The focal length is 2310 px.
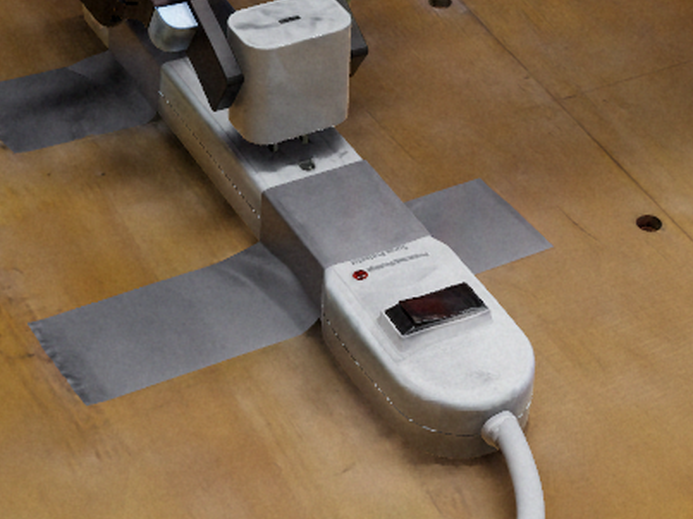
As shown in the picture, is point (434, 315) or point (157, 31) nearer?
point (434, 315)

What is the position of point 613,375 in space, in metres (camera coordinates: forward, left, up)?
(0.800, -0.092, -0.040)

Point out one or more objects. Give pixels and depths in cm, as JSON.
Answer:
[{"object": "white power strip", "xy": [492, 358], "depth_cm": 76.2}]

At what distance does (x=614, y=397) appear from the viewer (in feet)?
2.597

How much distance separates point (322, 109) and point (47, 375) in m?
0.138

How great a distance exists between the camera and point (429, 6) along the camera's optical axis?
0.965 metres

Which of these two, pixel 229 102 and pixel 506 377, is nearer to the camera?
pixel 506 377

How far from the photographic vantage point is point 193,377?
31.07 inches

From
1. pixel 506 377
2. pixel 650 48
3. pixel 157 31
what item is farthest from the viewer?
pixel 650 48

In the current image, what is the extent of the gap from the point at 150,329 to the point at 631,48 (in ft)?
0.849

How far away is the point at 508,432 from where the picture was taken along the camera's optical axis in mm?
749

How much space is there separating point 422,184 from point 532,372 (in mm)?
134

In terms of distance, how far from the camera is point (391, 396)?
30.04 inches

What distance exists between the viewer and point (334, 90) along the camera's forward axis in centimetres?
82.4

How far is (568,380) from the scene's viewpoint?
79.7 centimetres

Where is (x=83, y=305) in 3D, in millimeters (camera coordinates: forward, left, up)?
(814, 93, -16)

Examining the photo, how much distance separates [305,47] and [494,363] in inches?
5.25

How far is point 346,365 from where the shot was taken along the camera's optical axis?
2.588ft
